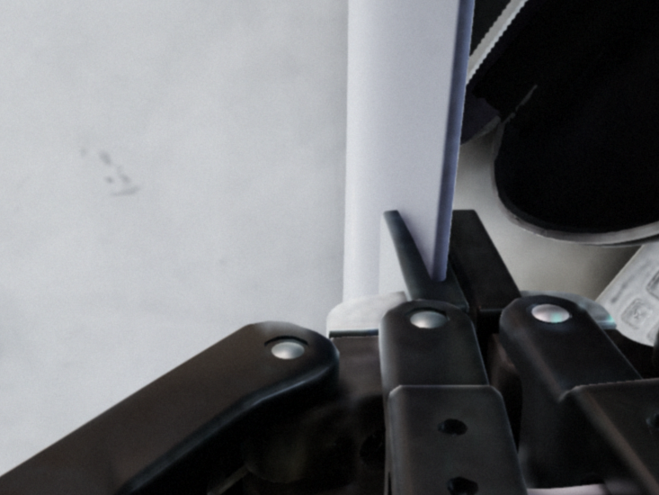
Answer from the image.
depth from camera for point <132, 157> Answer: 28.5 cm
What's the z-distance of point <109, 481> from the camera? Answer: 9.7 cm
Depth reading at point <370, 70>? Answer: 19.3 cm
Out of point <546, 15> and point <549, 346>, which one is the farther away? Answer: point <546, 15>
Tell me the distance from the viewpoint to point <321, 44>. Answer: 27.6 cm
Estimate how far from the lens point <613, 137> is. Answer: 23.9 cm
If I drew a straight line from point <109, 481> to point <546, 15>, how long would it be? Answer: 16.9 cm
